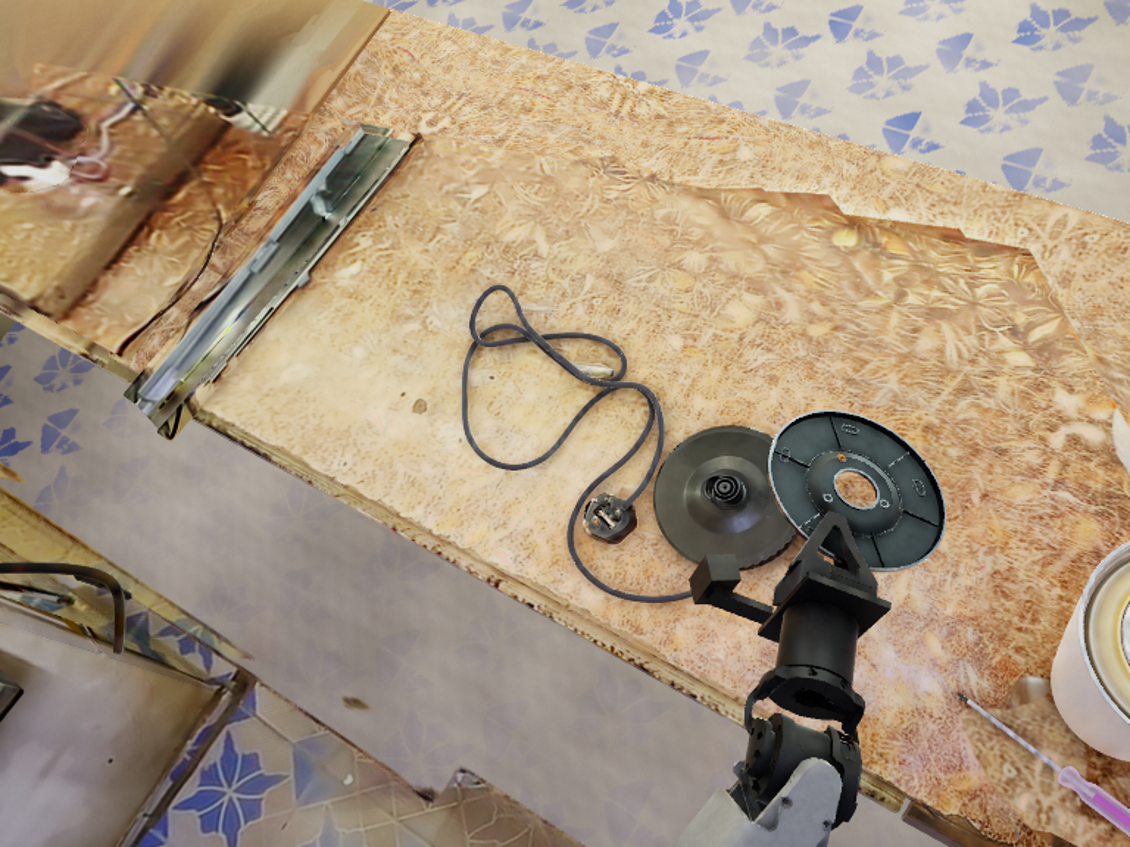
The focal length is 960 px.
Please, the length of the long grey metal strip? (Unit: millimetres) Answer: 482 millimeters
I'd like to know which is nearer the camera: the black power cord or the purple screwdriver. Answer: the purple screwdriver
Which is closer: the long grey metal strip, the black base plate? Answer: the black base plate
